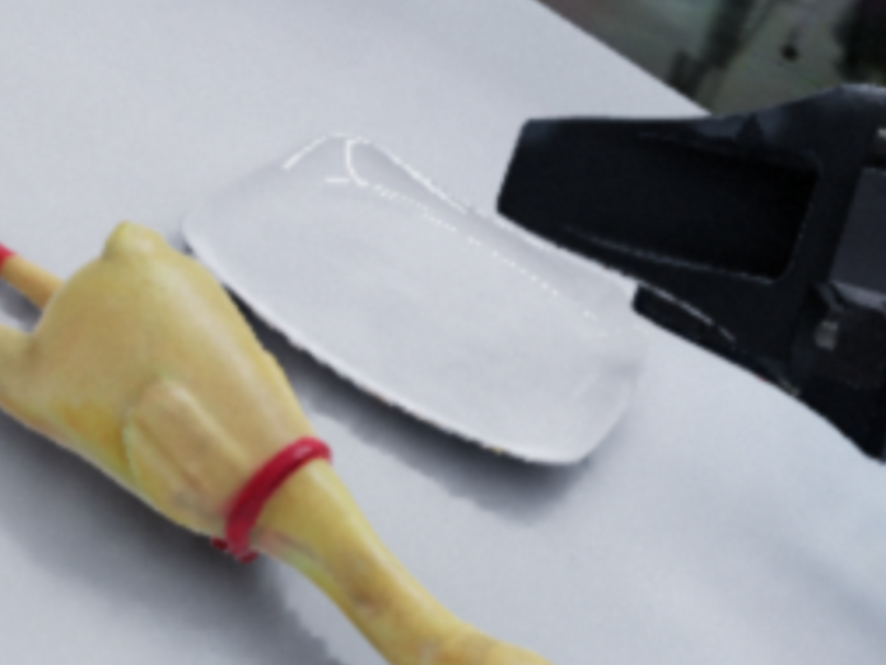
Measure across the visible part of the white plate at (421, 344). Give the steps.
True size ≈ 23.8 cm
Opposite edges: (231, 185), (622, 412)
Apparent size = √((622 - 231)² + (412 - 185)²) = 452 px
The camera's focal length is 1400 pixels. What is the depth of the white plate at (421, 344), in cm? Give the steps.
Depth = focal length · true size / apparent size = 1400 · 23.8 / 452 = 73.7 cm
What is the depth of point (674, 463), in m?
0.726
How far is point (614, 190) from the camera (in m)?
0.275
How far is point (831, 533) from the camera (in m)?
0.730
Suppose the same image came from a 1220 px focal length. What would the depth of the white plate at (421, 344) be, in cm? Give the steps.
Depth = focal length · true size / apparent size = 1220 · 23.8 / 452 = 64.2 cm
